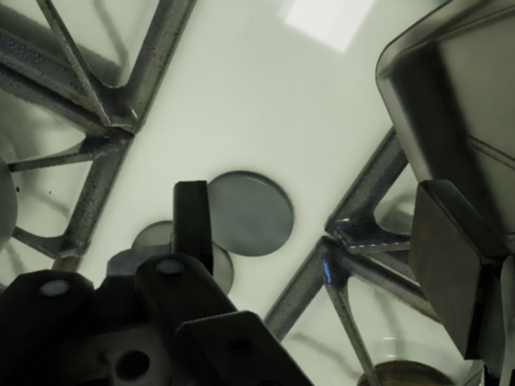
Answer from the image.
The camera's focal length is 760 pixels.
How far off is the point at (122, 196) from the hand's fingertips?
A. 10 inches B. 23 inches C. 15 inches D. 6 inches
C.
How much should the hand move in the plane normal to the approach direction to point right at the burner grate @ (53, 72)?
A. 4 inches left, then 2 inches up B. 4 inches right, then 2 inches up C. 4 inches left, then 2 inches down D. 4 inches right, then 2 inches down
C.
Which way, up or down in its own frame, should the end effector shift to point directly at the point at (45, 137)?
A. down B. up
A.
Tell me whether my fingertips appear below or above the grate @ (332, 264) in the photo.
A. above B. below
A.
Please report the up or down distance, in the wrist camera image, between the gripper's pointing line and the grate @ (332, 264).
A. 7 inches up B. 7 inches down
B.
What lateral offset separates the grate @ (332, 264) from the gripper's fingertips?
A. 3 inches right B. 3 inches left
A.
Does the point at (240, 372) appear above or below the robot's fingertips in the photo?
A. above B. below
B.
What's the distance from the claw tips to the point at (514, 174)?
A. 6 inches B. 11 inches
B.
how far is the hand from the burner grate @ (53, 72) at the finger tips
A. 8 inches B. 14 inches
B.
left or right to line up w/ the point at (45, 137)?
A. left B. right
A.
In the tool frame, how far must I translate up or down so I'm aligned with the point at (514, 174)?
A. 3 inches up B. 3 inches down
B.
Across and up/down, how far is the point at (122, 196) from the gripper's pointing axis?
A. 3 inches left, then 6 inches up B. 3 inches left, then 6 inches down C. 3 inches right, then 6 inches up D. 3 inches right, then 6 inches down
B.
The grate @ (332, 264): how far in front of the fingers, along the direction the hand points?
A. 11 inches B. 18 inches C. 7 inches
A.
